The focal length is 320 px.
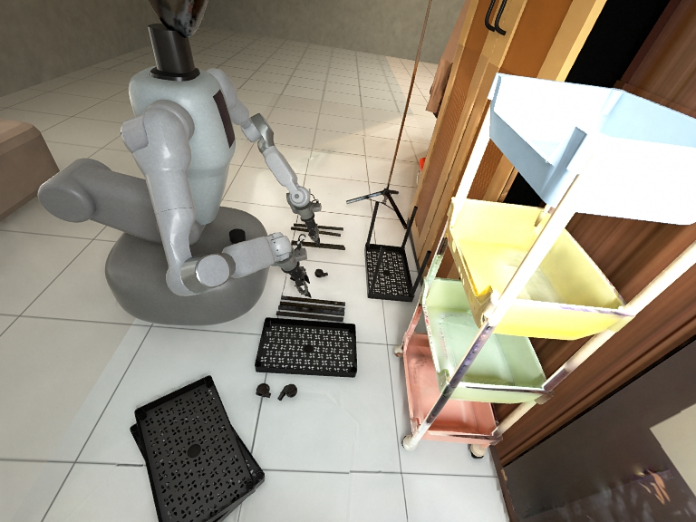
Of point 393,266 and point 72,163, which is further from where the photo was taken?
point 393,266

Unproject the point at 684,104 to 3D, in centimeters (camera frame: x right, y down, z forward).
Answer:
(56.4, -26.2, 53.3)

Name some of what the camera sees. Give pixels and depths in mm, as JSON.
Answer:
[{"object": "multicoloured trolley rack", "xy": [506, 294], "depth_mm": 514}, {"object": "black base tray", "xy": [386, 296], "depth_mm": 1456}]

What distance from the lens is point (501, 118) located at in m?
0.567

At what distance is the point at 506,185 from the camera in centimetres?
86.8

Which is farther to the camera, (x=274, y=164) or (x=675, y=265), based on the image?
(x=274, y=164)

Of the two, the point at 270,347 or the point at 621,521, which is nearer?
the point at 621,521

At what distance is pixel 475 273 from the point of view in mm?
743

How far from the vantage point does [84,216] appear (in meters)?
1.038

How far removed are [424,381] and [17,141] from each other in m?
2.133

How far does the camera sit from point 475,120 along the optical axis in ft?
3.548

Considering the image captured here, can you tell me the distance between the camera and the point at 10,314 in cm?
116.4

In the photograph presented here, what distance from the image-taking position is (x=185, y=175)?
77.6cm

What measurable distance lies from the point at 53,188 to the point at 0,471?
782 millimetres

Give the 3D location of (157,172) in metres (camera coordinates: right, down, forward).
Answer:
(-0.437, -0.203, 0.729)

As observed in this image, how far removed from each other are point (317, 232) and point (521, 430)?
115.3cm

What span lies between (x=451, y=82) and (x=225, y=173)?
3.329 feet

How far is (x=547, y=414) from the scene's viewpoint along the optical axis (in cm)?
76.2
